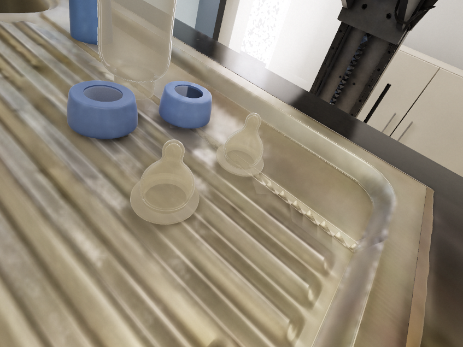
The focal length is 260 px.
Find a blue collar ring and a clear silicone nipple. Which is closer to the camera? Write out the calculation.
Blue collar ring: pixel (184, 111), depth ≈ 20.8 cm
Clear silicone nipple: pixel (245, 160), depth ≈ 18.6 cm
Comparison: 18.6 < 20.8
Closer to the camera: clear silicone nipple
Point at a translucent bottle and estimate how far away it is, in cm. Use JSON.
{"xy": [142, 25], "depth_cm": 18.4}
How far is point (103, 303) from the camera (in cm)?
10.5
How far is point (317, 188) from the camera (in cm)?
20.7
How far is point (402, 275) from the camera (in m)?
0.140
